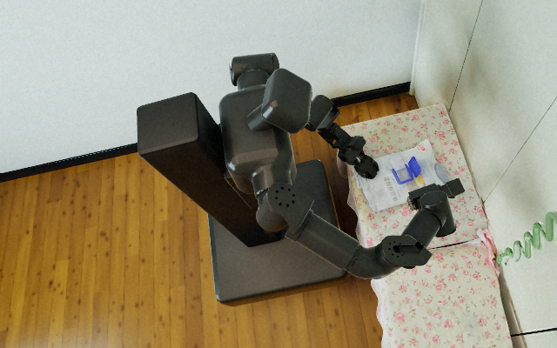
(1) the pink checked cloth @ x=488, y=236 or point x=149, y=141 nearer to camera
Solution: point x=149, y=141
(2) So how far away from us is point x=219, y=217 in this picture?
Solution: 1.49 m
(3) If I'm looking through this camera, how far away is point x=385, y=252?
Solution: 1.02 m
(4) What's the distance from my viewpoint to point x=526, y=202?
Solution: 1.16 m
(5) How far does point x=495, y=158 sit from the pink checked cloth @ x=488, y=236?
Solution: 0.33 m
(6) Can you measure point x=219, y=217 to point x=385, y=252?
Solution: 0.66 m
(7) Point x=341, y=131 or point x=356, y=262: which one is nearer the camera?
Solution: point x=356, y=262
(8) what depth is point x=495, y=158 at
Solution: 1.34 m
